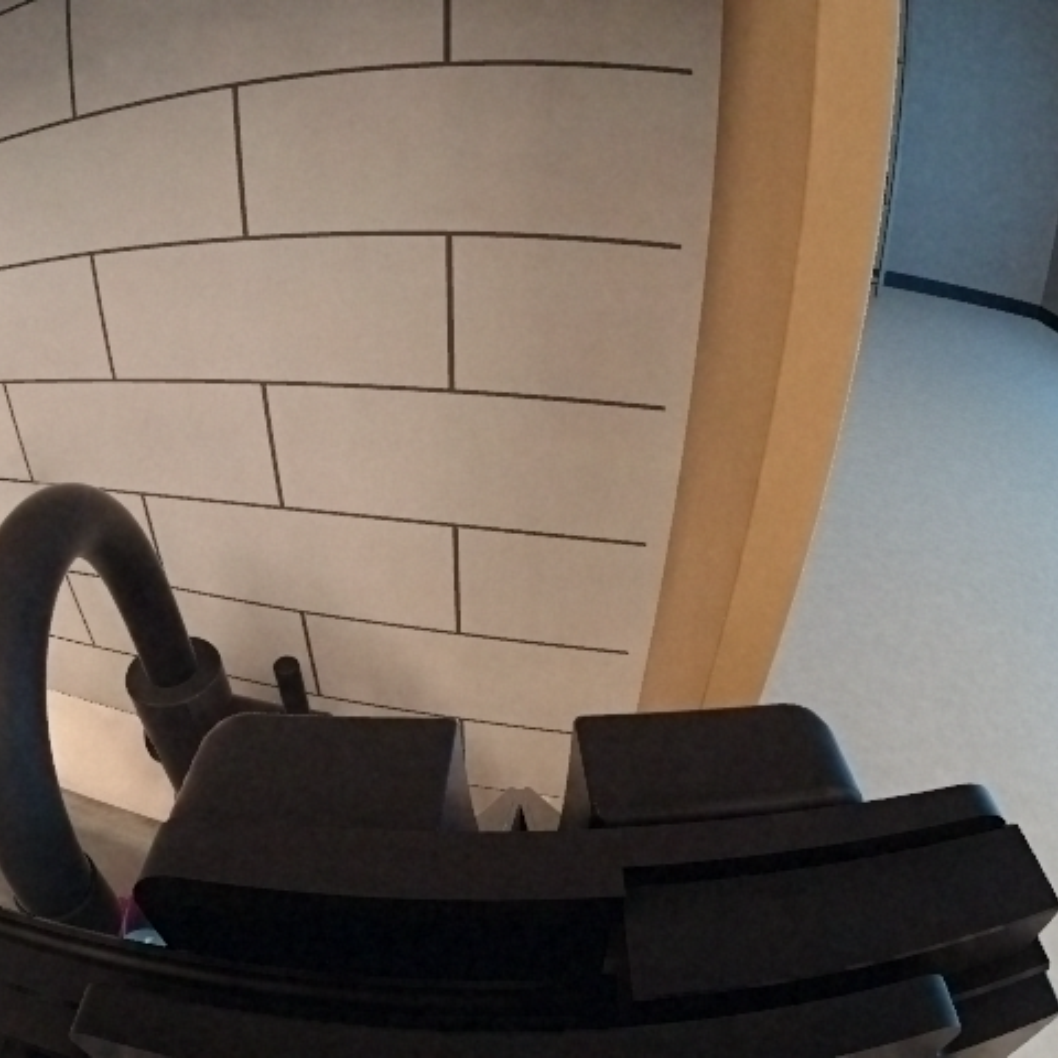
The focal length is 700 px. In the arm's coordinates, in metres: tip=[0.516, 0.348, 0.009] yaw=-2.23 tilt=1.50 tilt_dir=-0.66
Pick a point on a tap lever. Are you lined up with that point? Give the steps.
Tap lever: at (287, 682)
Where the gripper would land if lowered vertically: (510, 929)
Gap right in the image ≈ -0.063 m
Gap up in the image ≈ 0.034 m
Image right, in the arm's axes = (cos(yaw), sin(yaw)) = (cos(-2.23), sin(-2.23)) = (-0.612, -0.790)
Image up, in the arm's axes = (-sin(yaw), cos(yaw)) = (0.790, -0.612)
Move = gap right · image right + gap up · image up = -0.063 · (-0.612, -0.790) + 0.034 · (0.790, -0.612) = (0.065, 0.029) m
New position = tip + move = (0.516, 0.348) + (0.065, 0.029) = (0.581, 0.377) m
Length of the move = √(0.065² + 0.029²) = 0.071 m
Lined up (within 0.02 m)? 0.071 ≥ 0.02, so no
